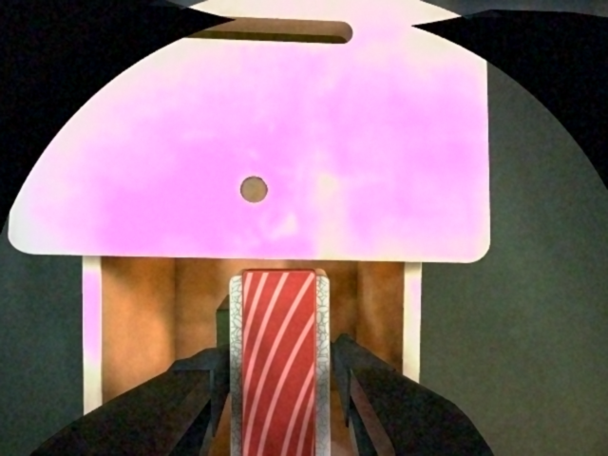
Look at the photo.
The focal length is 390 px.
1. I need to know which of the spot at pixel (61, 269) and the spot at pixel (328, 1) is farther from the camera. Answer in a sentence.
That's the spot at pixel (61, 269).
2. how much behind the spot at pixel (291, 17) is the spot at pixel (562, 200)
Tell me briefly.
11.5cm behind.
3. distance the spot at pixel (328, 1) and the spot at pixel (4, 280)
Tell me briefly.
Somewhere around 22.7cm.
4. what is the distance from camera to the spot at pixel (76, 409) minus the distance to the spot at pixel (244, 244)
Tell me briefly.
Looks like 9.7cm.
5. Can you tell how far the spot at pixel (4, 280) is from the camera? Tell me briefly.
Roughly 22.0cm from the viewpoint.
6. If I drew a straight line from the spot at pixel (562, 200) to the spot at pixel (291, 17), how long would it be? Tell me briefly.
Around 20.9cm, point to point.
